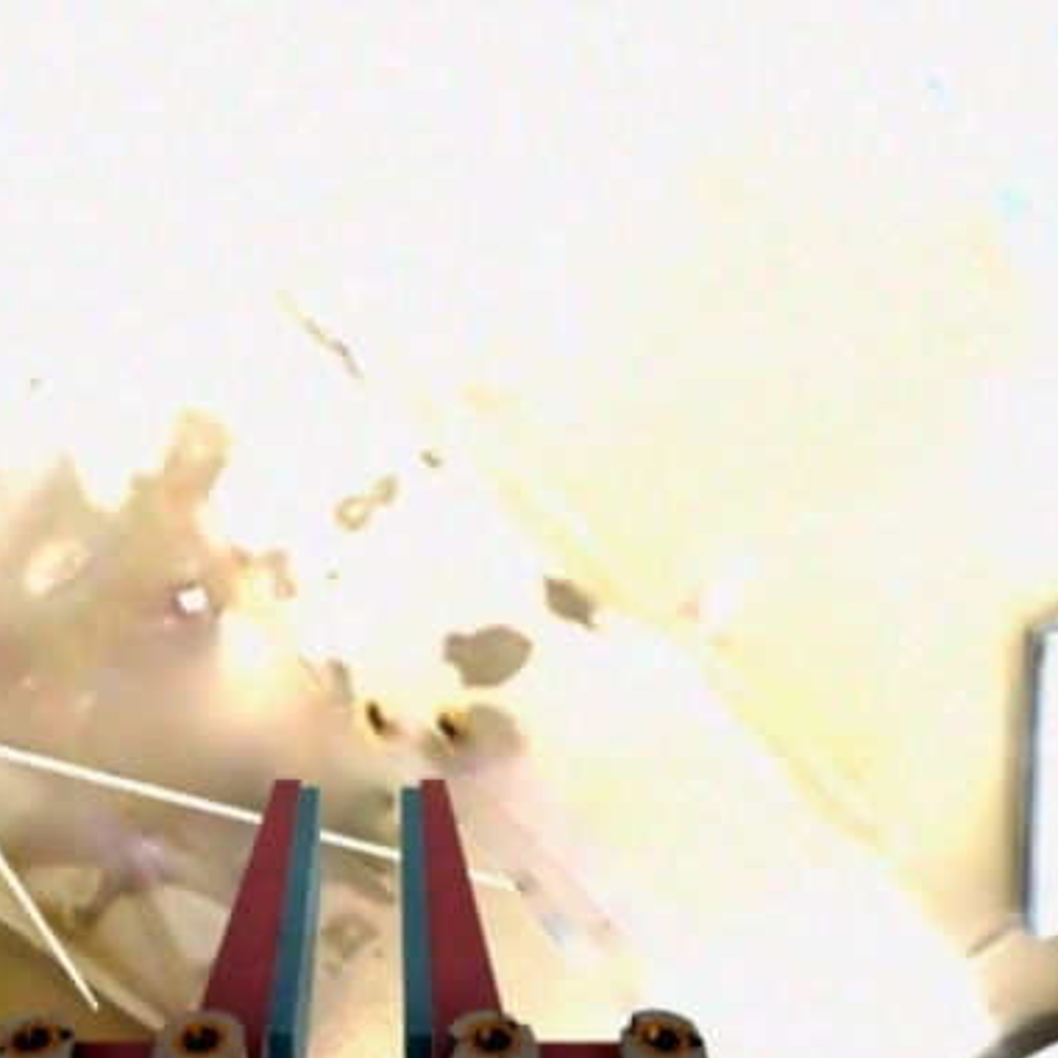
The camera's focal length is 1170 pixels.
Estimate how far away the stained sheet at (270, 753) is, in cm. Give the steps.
True size: about 13.5 cm
Edge pixels: (61, 965), (526, 495)
Apparent size = sqrt((526 - 61)^2 + (965 - 495)^2) = 661 px
Depth = focal length * true size / apparent size = 1170 * 13.5 / 661 = 23.9 cm
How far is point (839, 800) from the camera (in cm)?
24.2
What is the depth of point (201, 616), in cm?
21.8
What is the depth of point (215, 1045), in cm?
12.9
